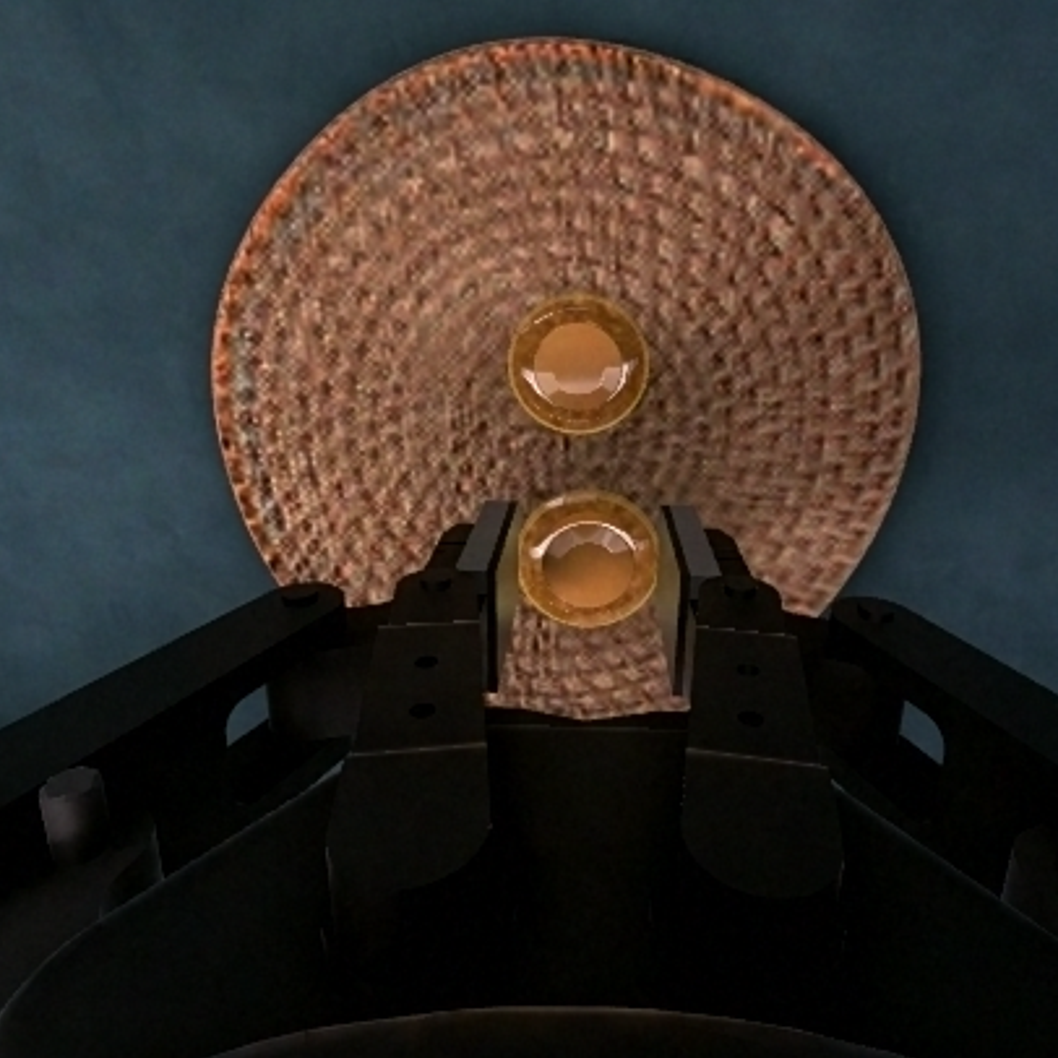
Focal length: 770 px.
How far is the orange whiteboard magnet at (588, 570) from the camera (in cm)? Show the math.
Physical size ~ 3.0 cm
Endpoints: (588, 489), (588, 628)
Apparent size = 628 - 489 = 139 px
Depth = focal length * physical size / apparent size = 770 * 3.0 / 139 = 16.6 cm
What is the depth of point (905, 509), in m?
0.184
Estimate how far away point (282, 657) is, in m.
0.098
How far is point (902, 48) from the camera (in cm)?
15.6
